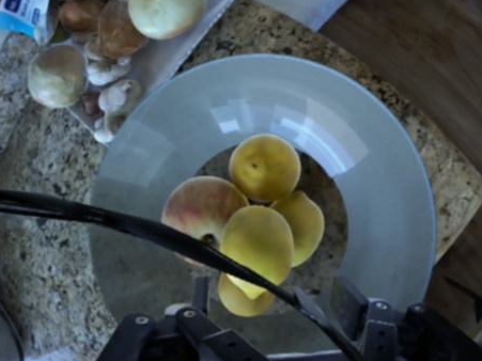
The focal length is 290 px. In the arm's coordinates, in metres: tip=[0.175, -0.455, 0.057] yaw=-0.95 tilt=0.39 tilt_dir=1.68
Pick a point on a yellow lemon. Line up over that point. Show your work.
Yellow lemon: at (252, 166)
Spot straight below the gripper: (278, 272)
Offset right in the image ≈ -0.024 m
Offset up in the image ≈ 0.078 m
Image right, in the arm's axes = (cos(yaw), sin(yaw)) = (cos(-0.95), sin(-0.95)) = (0.582, -0.813)
Image up, in the arm's axes = (-sin(yaw), cos(yaw)) = (0.813, 0.582)
Move = offset right · image right + offset up · image up = -0.024 · (0.582, -0.813) + 0.078 · (0.813, 0.582) = (0.049, 0.065) m
Target = tip + move = (0.175, -0.455) + (0.049, 0.065) = (0.224, -0.390) m
Length of the move = √(0.049² + 0.065²) = 0.081 m
Lined up to begin with (within 0.02 m)? 0.081 ≥ 0.02, so no
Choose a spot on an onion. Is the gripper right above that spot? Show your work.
Onion: at (159, 4)
Spot straight below the gripper: (278, 272)
Offset right in the image ≈ -0.117 m
Offset up in the image ≈ 0.258 m
Image right, in the arm's axes = (cos(yaw), sin(yaw)) = (cos(-0.95), sin(-0.95)) = (0.582, -0.813)
Image up, in the arm's axes = (-sin(yaw), cos(yaw)) = (0.813, 0.582)
Move = offset right · image right + offset up · image up = -0.117 · (0.582, -0.813) + 0.258 · (0.813, 0.582) = (0.142, 0.245) m
Target = tip + move = (0.175, -0.455) + (0.142, 0.245) = (0.317, -0.210) m
Length of the move = √(0.142² + 0.245²) = 0.283 m
Lined up (within 0.02 m)? 0.283 ≥ 0.02, so no
